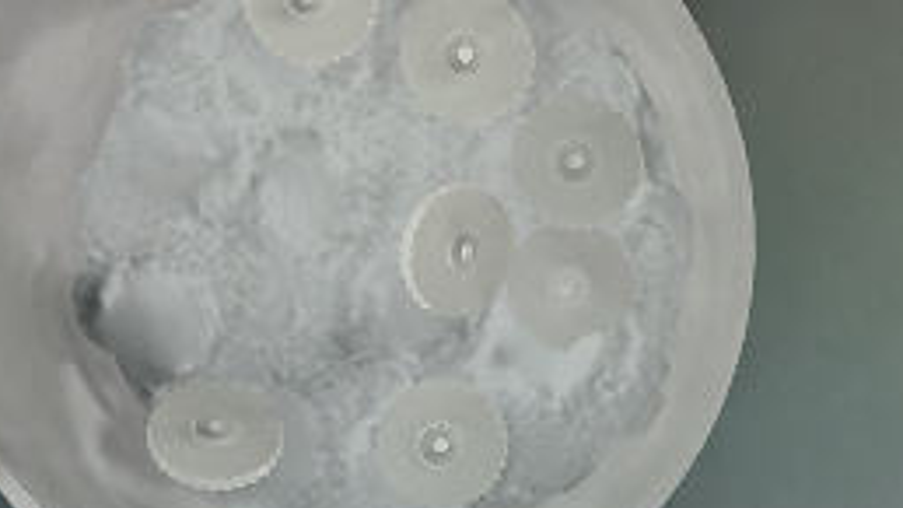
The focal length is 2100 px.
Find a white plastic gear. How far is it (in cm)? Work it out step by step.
Location: (596, 180)
Opposite edges: (577, 95), (577, 227)
Span in pixels = 227 − 95 = 132 px
True span ≈ 1.6 cm
Distance = focal length × true span ÷ span in pixels = 2100 × 1.6 ÷ 132 = 25.5 cm
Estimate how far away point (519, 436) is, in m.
0.259
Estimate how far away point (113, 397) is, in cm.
26.1
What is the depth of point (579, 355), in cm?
25.5
